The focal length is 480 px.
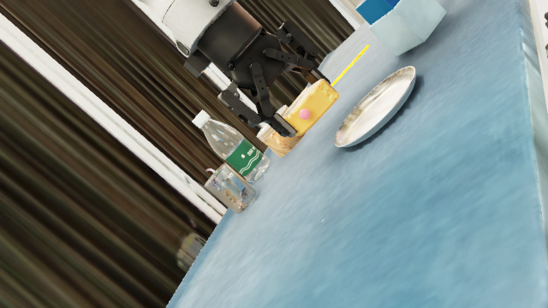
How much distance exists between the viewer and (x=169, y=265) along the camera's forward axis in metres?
0.895

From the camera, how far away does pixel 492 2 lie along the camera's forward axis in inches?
22.65

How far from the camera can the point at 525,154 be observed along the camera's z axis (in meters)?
0.305

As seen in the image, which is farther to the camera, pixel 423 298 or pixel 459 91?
pixel 459 91

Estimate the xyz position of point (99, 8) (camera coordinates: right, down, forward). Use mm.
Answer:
(-448, -373, 1232)

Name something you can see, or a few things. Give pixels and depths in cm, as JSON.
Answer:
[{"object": "pale block", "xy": [410, 26], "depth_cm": 68.9}, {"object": "silver plate", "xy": [365, 110], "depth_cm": 66.6}, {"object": "silver metal pitcher", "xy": [226, 177], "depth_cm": 81.3}, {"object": "clear bottle", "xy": [230, 137], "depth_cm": 92.2}]

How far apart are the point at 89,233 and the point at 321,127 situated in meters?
0.443

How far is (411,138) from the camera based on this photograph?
47.4cm

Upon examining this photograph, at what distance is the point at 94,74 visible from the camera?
1.067 meters

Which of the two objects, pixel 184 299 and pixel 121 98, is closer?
pixel 184 299

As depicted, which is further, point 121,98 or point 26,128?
point 121,98

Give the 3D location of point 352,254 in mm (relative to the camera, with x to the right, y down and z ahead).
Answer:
(65, 83, 395)

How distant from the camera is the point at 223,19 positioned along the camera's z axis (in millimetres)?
562

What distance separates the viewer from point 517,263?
0.244 metres

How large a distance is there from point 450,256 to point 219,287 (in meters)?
0.394

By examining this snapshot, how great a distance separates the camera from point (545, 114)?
35.5 centimetres

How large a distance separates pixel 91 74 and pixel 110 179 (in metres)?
0.285

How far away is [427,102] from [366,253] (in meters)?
0.209
